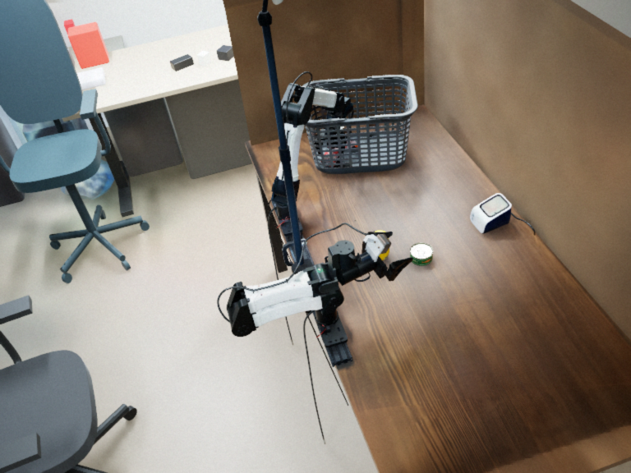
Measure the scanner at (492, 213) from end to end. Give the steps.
Physical size ≈ 14.1 cm
Endpoints: (474, 225), (510, 203)
Size in pixels = sqrt((510 - 474)^2 + (225 - 203)^2) = 42 px
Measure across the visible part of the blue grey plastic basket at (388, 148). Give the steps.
Physical size ≈ 37.9 cm
Endpoints: (305, 128), (409, 121)
Size in pixels = sqrt((409 - 305)^2 + (128 - 121)^2) = 104 px
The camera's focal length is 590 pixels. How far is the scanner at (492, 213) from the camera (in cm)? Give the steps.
Distance from the camera = focal length * physical size / size in pixels = 590 * 14.1 / 42 = 198.1 cm
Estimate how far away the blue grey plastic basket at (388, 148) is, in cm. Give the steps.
Distance from the camera = focal length * physical size / size in pixels = 590 * 37.9 / 104 = 215.0 cm
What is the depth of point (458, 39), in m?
2.15
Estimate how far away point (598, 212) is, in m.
1.62
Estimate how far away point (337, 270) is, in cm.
162.3
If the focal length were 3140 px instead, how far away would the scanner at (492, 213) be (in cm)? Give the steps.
Distance from the camera = focal length * physical size / size in pixels = 3140 * 14.1 / 42 = 1054.1 cm
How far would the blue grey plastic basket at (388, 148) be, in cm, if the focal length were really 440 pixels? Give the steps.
Distance from the camera = focal length * physical size / size in pixels = 440 * 37.9 / 104 = 160.3 cm
